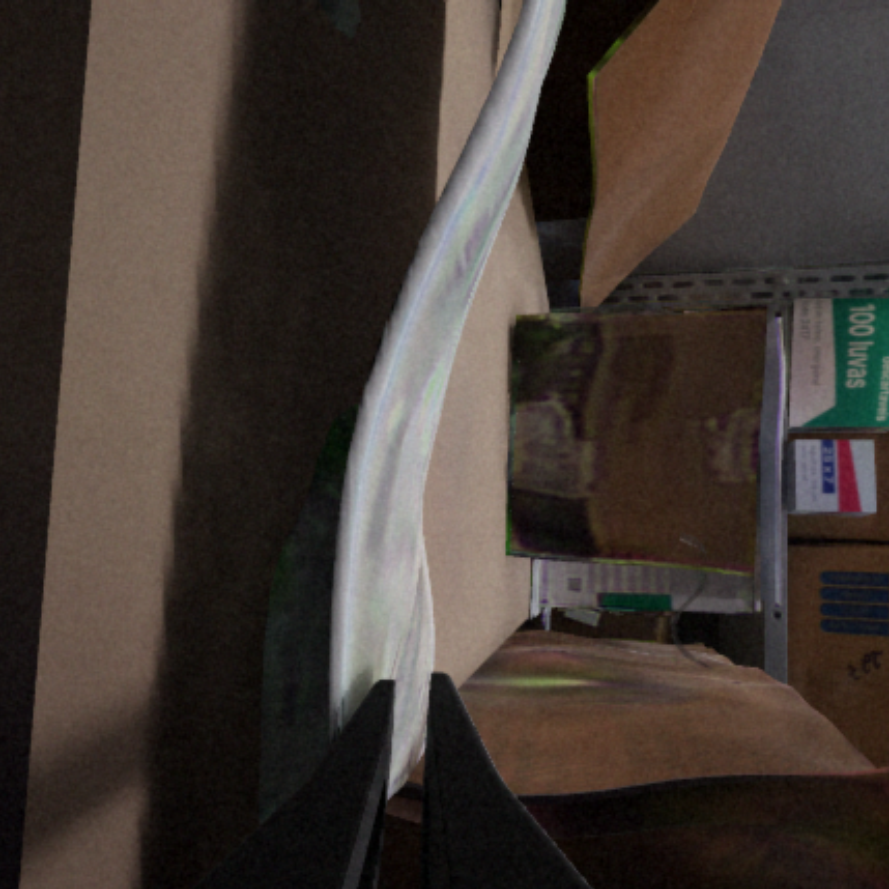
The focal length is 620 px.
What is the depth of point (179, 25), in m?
0.095
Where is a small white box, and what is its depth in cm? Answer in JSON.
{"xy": [838, 488], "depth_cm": 79.5}
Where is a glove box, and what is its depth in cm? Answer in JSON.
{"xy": [838, 338], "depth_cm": 82.8}
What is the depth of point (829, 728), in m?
0.282
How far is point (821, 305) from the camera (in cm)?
83.4
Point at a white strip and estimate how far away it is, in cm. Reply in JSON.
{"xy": [523, 61], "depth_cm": 10.6}
